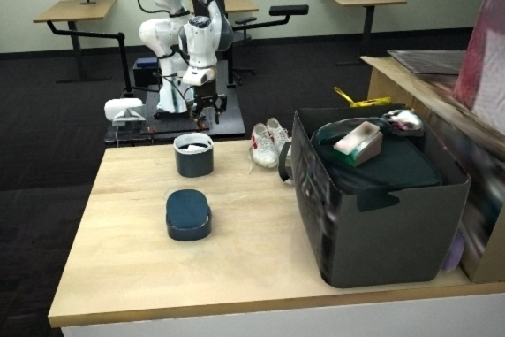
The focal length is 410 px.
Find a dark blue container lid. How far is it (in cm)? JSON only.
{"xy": [181, 215], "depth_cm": 112.2}
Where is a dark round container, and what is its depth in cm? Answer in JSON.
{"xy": [197, 161], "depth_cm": 138.8}
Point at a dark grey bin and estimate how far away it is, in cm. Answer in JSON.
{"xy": [391, 218], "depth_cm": 88.7}
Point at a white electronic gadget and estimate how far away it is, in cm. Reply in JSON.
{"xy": [117, 106], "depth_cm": 183.8}
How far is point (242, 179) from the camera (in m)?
1.401
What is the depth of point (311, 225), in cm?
104.2
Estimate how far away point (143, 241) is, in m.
1.153
